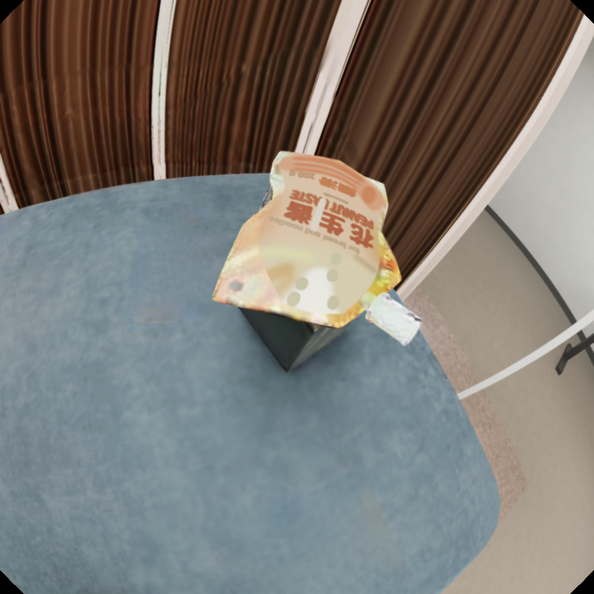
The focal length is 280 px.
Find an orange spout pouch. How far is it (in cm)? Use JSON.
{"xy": [293, 270], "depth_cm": 14.9}
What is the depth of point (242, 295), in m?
0.141
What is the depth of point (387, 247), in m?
0.189
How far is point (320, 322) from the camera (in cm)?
14.1
